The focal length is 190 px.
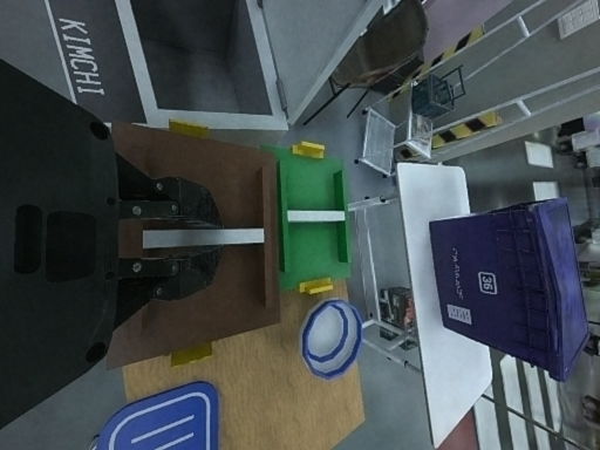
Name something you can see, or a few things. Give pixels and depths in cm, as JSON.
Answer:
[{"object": "bowl", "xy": [328, 333], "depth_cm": 35.0}, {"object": "purple tote", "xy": [495, 288], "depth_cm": 68.1}, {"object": "chair", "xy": [354, 72], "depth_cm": 124.1}, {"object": "teal basket", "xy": [433, 107], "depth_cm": 136.6}]

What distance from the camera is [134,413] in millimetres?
232

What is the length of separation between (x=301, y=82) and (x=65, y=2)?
29.5 centimetres

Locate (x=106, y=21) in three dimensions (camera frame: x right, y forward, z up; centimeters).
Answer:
(-24.9, 24.9, 26.2)

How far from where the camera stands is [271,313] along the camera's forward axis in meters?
0.23

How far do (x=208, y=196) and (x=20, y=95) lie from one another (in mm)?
112

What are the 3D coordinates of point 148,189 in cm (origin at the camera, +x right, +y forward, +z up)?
(-7.9, 10.1, 1.9)

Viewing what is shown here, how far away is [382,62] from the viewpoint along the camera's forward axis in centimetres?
129.8

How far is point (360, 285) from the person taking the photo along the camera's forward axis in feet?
5.41

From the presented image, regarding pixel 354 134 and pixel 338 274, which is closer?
pixel 338 274

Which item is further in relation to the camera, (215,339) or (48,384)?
(215,339)

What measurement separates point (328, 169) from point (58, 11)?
0.38 m

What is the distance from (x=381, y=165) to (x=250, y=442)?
191.5cm

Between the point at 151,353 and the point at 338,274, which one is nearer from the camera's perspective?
the point at 151,353

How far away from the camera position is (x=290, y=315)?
34.1 centimetres

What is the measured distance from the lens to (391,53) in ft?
4.16

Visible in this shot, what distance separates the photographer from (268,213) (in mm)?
207

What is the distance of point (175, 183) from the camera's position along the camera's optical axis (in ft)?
0.38
